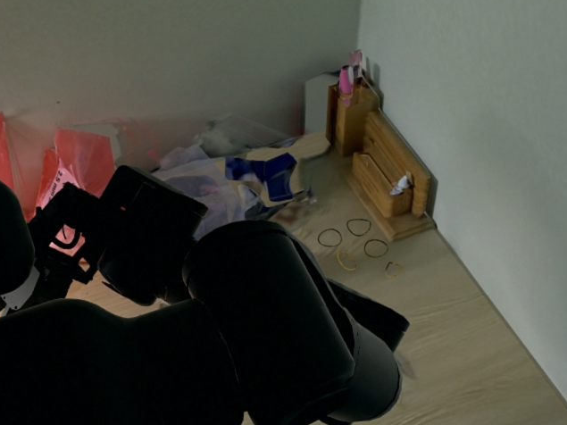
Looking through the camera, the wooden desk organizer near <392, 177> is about 149 cm away.
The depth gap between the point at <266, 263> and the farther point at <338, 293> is 32 cm.
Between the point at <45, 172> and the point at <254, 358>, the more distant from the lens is the point at <45, 172>.
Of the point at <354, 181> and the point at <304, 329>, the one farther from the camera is the point at <354, 181>.
